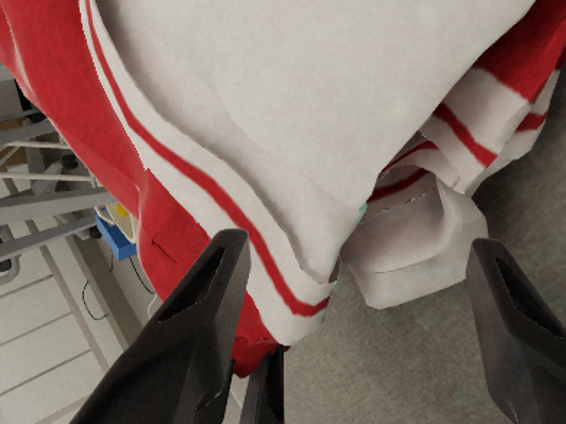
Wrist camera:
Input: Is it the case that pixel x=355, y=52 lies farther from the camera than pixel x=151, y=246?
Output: No.
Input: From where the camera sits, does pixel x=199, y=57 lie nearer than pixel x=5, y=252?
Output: Yes.
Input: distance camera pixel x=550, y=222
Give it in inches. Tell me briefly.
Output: 5.3 inches.
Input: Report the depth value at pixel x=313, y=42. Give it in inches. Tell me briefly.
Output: 4.1 inches.
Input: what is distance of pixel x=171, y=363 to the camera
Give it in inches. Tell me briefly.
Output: Looks like 2.7 inches.
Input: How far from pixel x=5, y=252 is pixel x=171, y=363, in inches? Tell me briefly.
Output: Somewhere around 76.9 inches.
